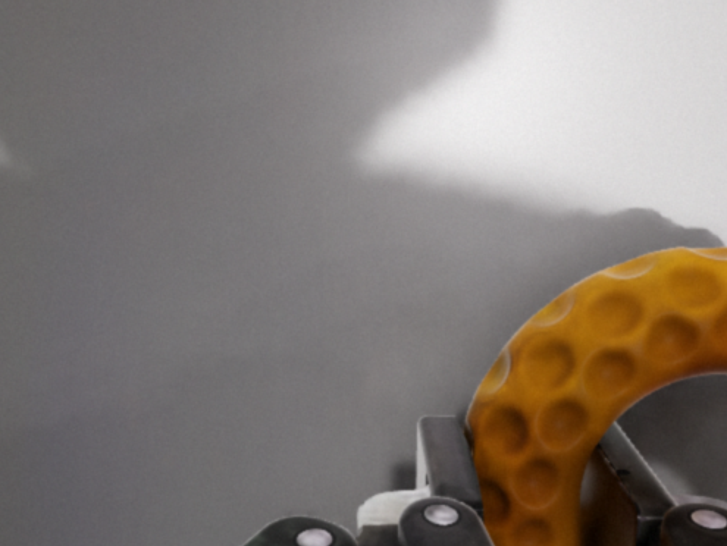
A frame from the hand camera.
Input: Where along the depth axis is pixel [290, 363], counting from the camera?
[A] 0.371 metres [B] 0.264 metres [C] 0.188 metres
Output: C
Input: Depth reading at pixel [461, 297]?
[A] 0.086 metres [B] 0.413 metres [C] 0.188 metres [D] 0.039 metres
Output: C
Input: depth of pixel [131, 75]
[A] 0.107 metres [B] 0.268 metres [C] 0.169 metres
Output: C
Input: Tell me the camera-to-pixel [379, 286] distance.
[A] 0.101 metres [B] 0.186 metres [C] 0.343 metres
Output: B
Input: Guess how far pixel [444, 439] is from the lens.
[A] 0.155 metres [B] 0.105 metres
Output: A
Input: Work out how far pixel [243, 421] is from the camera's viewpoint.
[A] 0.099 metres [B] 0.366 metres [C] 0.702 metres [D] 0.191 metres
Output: D
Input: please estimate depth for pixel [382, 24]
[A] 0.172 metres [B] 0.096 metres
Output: A
